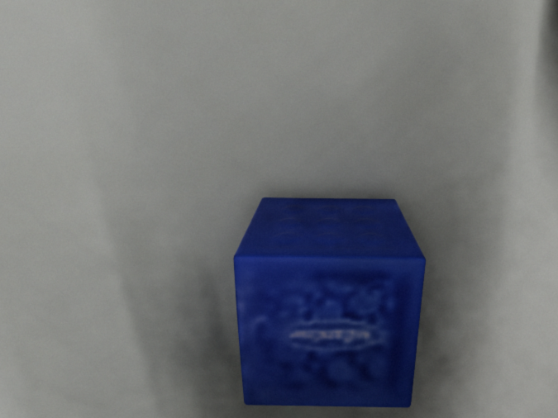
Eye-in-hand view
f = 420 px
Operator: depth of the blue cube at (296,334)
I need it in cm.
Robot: 12.6
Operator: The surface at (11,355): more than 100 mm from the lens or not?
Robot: Yes.
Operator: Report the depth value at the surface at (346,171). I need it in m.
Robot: 0.163
